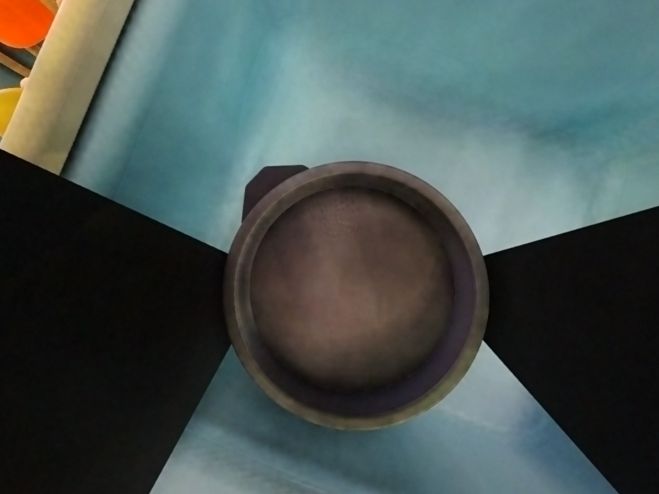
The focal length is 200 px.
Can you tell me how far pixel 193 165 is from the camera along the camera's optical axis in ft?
0.267

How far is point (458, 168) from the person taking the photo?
110mm

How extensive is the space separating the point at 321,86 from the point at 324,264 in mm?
111

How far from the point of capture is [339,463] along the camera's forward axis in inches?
2.27

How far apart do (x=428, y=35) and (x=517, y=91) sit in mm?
50

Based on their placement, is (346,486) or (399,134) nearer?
(346,486)

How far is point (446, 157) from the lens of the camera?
11.0 centimetres

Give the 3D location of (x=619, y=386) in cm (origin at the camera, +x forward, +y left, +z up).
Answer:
(3.4, -4.7, -2.3)

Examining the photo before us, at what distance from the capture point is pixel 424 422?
0.293 feet

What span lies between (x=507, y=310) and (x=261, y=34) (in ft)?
0.473

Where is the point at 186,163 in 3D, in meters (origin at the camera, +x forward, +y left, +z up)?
(0.079, 0.057, 0.033)

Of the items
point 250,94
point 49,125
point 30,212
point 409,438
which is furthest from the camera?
point 250,94

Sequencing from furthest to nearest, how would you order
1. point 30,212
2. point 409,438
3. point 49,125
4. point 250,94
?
point 250,94, point 409,438, point 49,125, point 30,212

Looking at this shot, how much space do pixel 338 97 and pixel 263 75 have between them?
41mm

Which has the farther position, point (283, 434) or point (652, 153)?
point (652, 153)

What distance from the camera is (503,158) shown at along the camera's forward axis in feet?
0.360

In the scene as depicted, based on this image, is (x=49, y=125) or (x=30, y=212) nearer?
(x=30, y=212)

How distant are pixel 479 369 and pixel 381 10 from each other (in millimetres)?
173

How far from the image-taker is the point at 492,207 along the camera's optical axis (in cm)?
10.9

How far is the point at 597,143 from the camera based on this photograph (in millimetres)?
106

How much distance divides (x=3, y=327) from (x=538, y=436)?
0.171 meters

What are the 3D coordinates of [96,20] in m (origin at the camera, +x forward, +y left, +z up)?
(0.050, 0.061, 0.059)

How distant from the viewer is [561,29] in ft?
0.251
